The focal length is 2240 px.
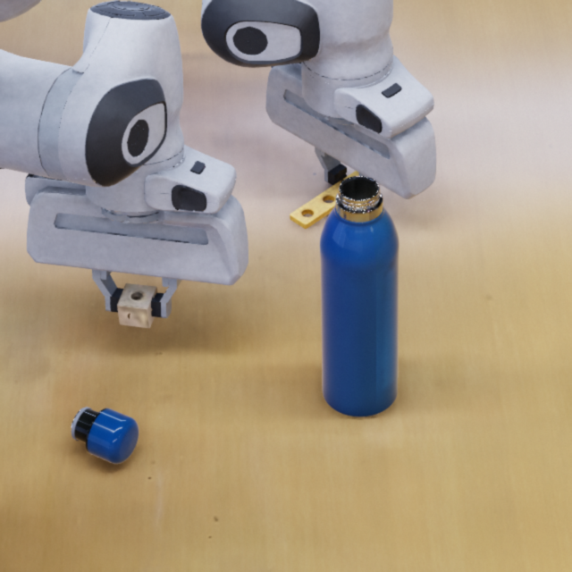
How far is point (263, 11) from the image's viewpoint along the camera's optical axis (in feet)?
6.716

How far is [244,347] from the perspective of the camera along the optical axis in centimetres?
207.5

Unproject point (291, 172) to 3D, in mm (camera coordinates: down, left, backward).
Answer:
(-116, -6, -2271)

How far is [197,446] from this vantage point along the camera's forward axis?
6.491 feet

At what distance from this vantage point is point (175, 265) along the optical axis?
6.564ft

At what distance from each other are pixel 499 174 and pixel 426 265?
161 millimetres

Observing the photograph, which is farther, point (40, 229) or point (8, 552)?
point (40, 229)

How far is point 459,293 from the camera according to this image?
212.4 centimetres

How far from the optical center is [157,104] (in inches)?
73.96

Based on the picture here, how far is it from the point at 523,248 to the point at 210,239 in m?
0.353

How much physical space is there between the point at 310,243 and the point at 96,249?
0.854 ft

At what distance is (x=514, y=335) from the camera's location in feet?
6.817

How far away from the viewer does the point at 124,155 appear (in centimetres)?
185.1

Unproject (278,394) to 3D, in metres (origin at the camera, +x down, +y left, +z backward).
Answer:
(0.098, 0.007, -2.026)

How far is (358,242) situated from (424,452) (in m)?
0.214

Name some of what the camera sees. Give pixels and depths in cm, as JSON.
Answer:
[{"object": "blue bottle", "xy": [366, 305], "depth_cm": 191.2}, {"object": "white block", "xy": [136, 298], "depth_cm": 205.0}]

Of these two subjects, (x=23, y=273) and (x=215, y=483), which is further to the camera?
(x=23, y=273)
